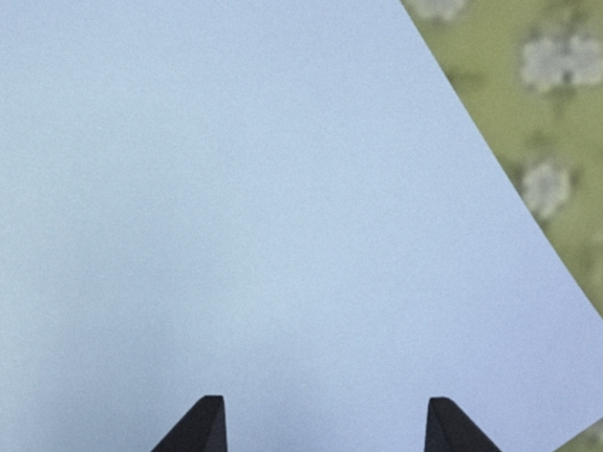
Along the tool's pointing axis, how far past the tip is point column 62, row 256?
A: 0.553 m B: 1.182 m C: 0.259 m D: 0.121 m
D

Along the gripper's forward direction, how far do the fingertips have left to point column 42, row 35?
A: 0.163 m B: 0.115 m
A

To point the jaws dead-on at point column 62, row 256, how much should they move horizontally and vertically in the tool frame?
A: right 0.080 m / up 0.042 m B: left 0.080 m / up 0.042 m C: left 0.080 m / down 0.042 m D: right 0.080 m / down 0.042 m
C

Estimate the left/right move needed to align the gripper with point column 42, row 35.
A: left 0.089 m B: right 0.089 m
A

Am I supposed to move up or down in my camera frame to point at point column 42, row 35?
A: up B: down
A

